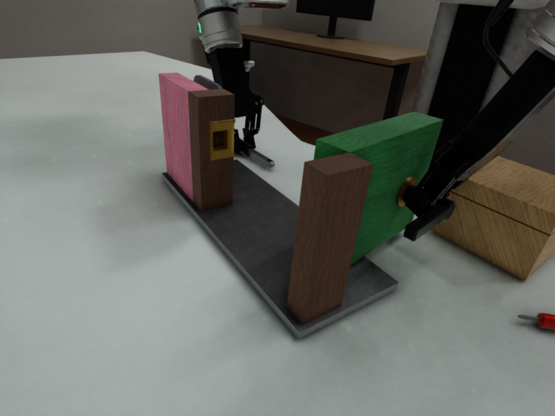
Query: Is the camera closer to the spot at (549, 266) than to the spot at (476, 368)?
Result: no
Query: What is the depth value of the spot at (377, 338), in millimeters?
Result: 273
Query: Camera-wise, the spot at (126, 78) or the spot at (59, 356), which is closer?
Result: spot at (59, 356)
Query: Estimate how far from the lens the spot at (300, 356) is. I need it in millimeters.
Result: 255
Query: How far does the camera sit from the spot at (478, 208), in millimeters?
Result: 360
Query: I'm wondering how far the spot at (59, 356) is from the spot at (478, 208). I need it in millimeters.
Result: 375
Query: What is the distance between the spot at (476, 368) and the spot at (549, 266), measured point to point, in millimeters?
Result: 182
